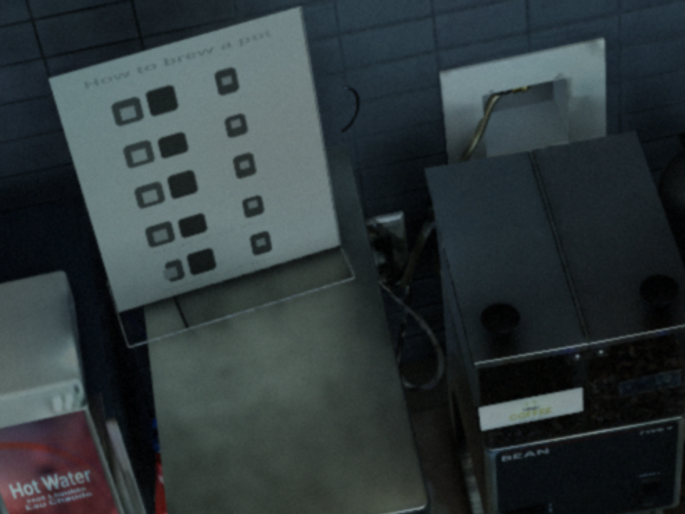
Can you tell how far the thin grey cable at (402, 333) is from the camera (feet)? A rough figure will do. Around 7 feet.
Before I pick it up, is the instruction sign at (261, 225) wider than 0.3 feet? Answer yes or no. yes
